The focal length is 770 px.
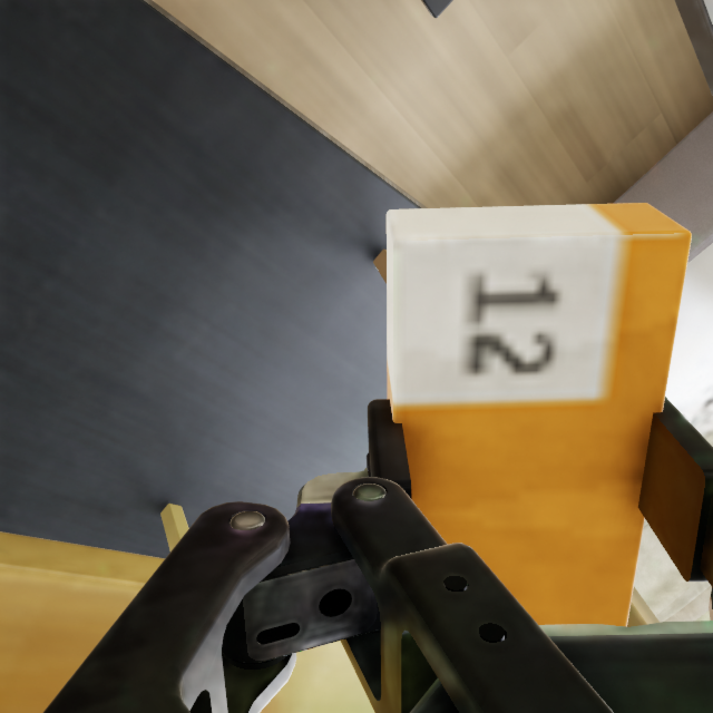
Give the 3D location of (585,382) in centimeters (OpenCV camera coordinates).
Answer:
(4.3, 0.5, 14.5)

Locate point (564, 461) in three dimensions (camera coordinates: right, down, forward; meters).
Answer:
(0.041, 0.021, 0.153)

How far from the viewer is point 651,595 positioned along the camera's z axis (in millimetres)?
1488

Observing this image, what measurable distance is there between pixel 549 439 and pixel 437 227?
47 millimetres

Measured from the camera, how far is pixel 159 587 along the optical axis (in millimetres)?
99

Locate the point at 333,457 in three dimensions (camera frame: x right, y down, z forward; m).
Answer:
(-0.031, 0.135, 1.036)

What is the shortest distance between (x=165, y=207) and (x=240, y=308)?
0.479ft

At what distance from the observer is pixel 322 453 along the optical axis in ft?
3.354

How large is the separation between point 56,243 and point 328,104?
1.943ft

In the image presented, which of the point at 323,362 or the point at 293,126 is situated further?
the point at 323,362

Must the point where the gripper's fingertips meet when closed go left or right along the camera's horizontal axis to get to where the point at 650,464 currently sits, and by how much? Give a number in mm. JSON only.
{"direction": "right", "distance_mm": 24}

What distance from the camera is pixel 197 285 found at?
0.779m

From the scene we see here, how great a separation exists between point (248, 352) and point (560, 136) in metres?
0.813

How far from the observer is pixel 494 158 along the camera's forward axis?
1.356 m

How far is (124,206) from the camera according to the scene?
695 mm

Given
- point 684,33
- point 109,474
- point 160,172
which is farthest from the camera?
point 684,33

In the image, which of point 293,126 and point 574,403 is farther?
point 293,126

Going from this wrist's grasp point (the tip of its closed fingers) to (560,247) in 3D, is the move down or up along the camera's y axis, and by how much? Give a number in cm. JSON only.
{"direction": "up", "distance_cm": 3.5}

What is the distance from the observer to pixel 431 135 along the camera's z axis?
1.273 metres

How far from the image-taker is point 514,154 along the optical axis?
136.7 centimetres

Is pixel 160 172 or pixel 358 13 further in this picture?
pixel 358 13

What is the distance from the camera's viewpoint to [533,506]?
0.515 ft

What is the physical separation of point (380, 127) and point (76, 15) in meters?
0.696

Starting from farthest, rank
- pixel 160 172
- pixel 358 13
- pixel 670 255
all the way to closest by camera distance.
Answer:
pixel 358 13, pixel 160 172, pixel 670 255

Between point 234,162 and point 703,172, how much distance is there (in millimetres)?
1004

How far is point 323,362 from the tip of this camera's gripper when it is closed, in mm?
753

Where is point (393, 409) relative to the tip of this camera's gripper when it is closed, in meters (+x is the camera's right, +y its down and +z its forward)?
(-0.026, -0.006, -0.020)
